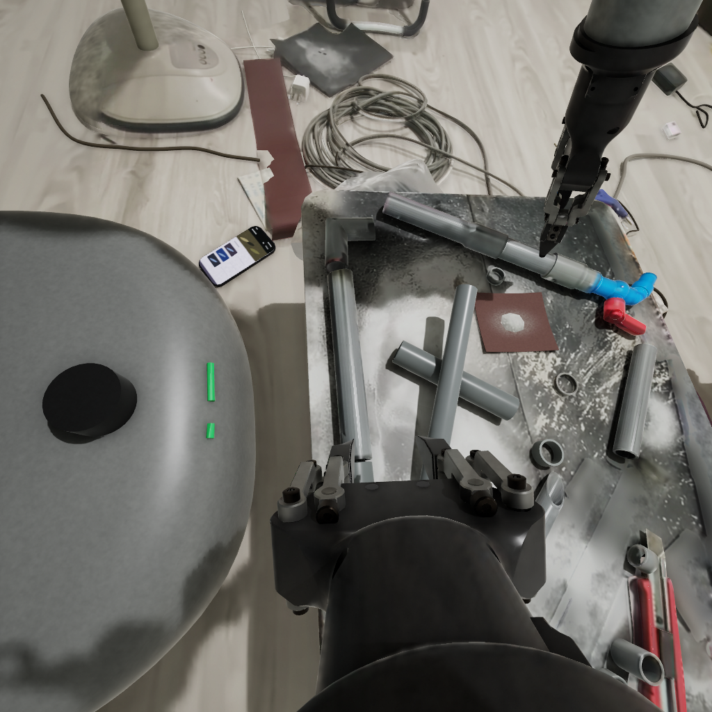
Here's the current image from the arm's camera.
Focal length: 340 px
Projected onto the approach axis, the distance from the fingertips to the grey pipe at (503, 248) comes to 202 millimeters.
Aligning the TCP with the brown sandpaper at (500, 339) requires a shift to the right.
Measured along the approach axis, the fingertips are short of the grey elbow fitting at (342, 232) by 177 millimeters.
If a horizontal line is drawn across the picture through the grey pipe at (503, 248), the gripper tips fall below it.
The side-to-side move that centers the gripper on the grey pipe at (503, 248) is 157 millimeters right.
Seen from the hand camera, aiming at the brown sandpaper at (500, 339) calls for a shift up.
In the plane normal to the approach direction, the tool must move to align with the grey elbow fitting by 39 millimeters left and 190 millimeters up.
